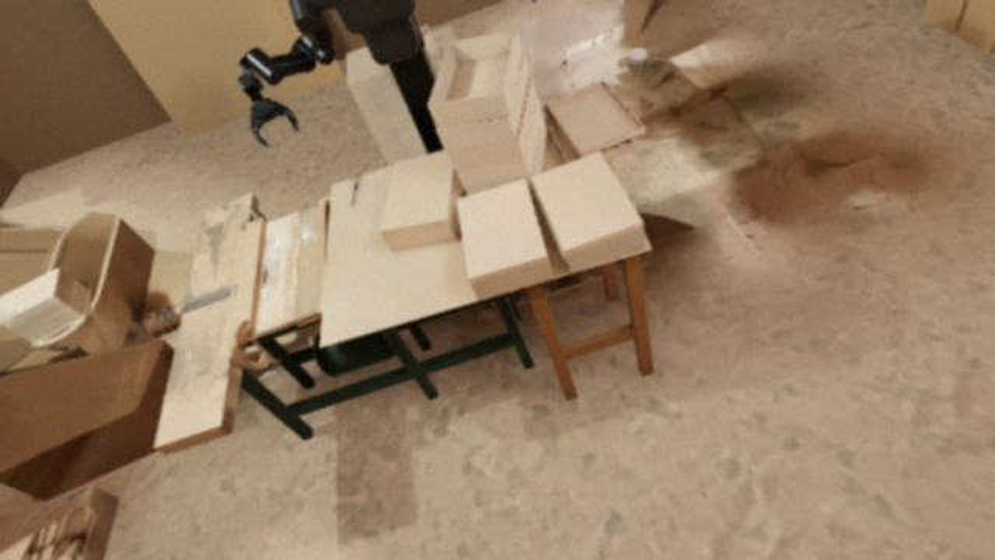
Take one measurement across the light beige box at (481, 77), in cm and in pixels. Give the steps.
Physical size ~ 26.6 cm
Edges: (434, 85), (519, 72)
Size in the image = sqrt((519 - 434)**2 + (85 - 72)**2) = 86 px
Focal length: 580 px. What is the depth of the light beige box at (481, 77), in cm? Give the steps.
Distance = focal length * physical size / size in the image = 580 * 26.6 / 86 = 179.4 cm
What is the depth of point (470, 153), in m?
1.825
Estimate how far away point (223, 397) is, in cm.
180.1
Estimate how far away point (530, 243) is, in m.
1.676
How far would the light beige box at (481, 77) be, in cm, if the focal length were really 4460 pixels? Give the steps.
Distance = focal length * physical size / size in the image = 4460 * 26.6 / 86 = 1379.5 cm
